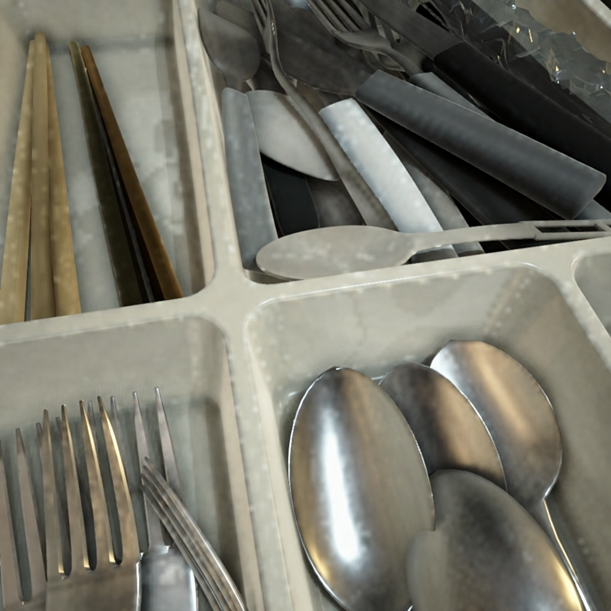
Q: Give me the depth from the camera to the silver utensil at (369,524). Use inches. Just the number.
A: 5.3
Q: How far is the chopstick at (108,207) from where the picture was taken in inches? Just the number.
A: 7.6
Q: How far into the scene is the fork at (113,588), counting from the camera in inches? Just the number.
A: 4.8
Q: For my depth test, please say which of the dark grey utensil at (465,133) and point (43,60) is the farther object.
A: point (43,60)
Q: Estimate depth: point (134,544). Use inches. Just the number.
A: 4.9
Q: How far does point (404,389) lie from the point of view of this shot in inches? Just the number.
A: 5.8
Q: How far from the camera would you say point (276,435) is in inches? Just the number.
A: 5.6
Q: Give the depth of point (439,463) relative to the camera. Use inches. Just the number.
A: 5.7
